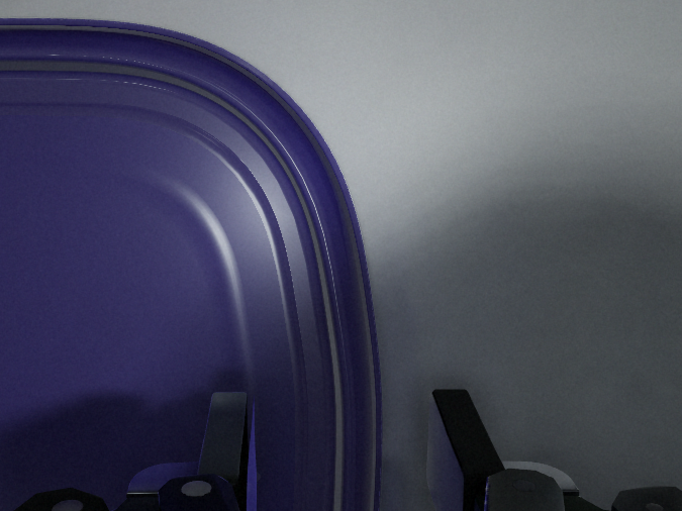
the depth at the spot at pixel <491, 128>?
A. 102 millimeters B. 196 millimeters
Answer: B.
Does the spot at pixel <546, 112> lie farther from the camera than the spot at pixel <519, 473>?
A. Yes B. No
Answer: A.
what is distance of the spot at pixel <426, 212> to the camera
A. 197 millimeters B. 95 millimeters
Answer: A.
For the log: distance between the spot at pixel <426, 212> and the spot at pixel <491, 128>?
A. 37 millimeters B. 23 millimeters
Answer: B.
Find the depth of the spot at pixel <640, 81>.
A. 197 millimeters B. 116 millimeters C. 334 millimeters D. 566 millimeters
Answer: A.
